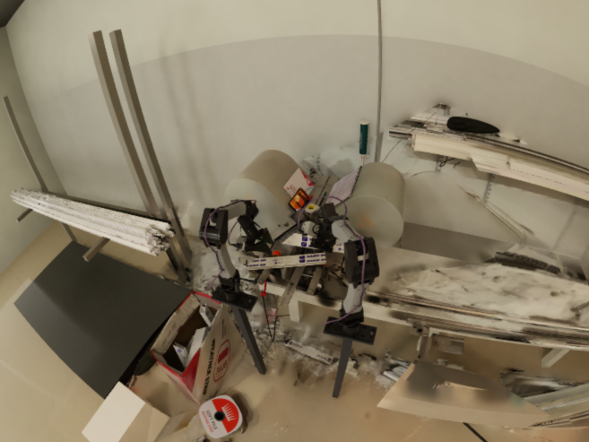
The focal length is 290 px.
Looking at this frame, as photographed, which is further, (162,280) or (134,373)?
(162,280)

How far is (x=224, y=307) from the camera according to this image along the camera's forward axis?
5.584ft

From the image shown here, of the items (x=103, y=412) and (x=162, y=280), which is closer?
(x=103, y=412)

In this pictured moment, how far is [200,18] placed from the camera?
1532mm

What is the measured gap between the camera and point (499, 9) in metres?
0.939

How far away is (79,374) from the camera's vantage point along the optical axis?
1.602 m

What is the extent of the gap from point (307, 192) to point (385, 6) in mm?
1152

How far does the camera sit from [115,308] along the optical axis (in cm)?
214.8

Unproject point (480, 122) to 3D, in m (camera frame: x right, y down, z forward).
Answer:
(1.068, -0.568, 1.326)

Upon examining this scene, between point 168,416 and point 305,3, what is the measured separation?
9.100 ft

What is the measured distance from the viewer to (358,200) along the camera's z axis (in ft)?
4.041

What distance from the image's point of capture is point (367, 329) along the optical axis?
106.5 centimetres

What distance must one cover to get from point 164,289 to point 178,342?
0.763 m

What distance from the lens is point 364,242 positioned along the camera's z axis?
84.0 centimetres

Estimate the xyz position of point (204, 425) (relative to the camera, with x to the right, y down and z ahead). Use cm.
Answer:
(-54.7, 128.0, 140.1)

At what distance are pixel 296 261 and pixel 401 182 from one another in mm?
659

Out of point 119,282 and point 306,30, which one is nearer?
point 306,30
